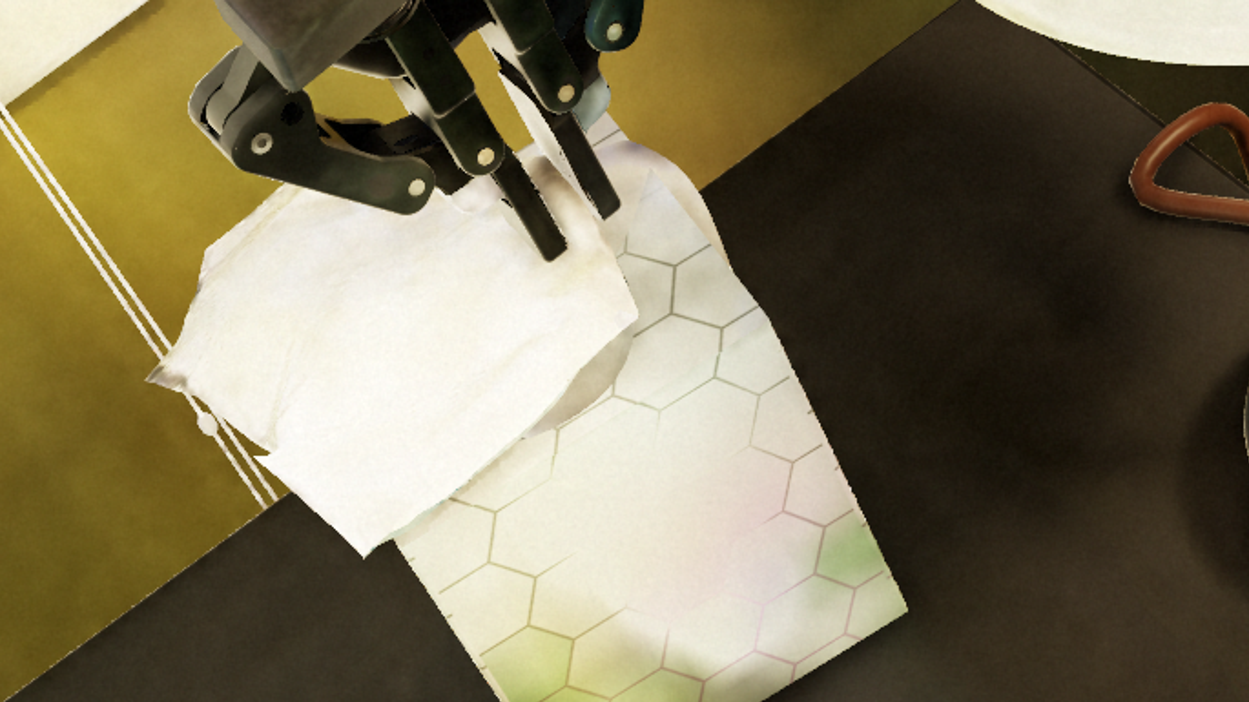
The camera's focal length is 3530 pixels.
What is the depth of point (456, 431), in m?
0.880
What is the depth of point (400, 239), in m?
0.935
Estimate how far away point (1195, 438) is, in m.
0.994
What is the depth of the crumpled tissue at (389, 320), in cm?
94.1
